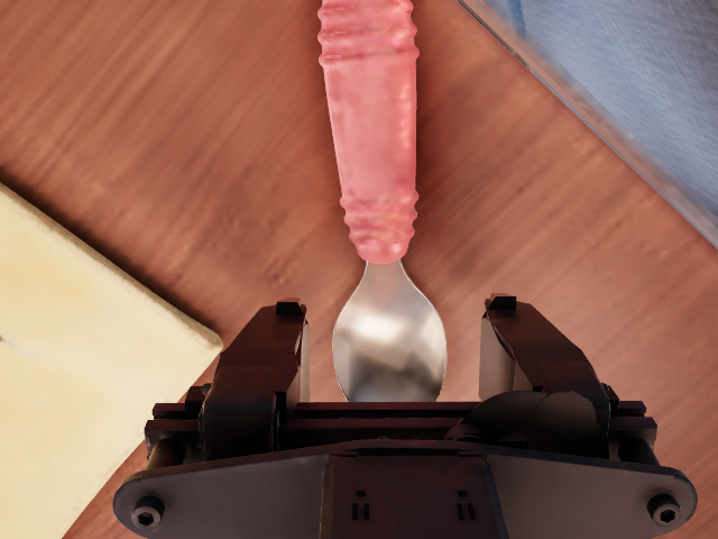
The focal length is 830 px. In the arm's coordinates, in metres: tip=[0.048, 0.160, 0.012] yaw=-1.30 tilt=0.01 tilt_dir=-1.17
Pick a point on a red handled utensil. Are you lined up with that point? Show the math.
Red handled utensil: at (378, 152)
Spot straight below the gripper: (390, 307)
Error right in the picture: about -0.005 m
Error up in the picture: about 0.047 m
Picture right, in the arm's axes = (cos(yaw), sin(yaw)) = (cos(-1.30), sin(-1.30)) = (0.267, -0.964)
Picture up, in the arm's axes = (-sin(yaw), cos(yaw)) = (0.964, 0.267)
Move = error right * picture right + error up * picture up = -0.005 * (0.267, -0.964) + 0.047 * (0.964, 0.267) = (0.044, 0.017) m
Goal = tip + move = (0.048, 0.160) + (0.044, 0.017) = (0.092, 0.177) m
Distance to move = sqrt(0.044^2 + 0.017^2) = 0.047 m
Lined up (within 0.02 m)? 0.047 >= 0.02, so no
